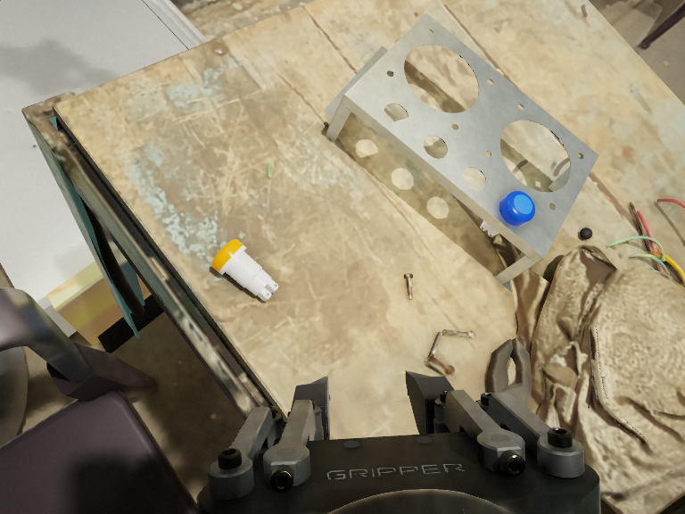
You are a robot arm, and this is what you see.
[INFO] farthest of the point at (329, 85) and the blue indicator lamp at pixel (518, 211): The point at (329, 85).
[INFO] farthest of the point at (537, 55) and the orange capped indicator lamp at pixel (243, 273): The point at (537, 55).
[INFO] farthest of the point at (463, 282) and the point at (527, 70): The point at (527, 70).
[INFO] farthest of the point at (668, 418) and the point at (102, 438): The point at (102, 438).
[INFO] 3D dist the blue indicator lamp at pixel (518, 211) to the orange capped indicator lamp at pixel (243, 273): 21.5 cm.
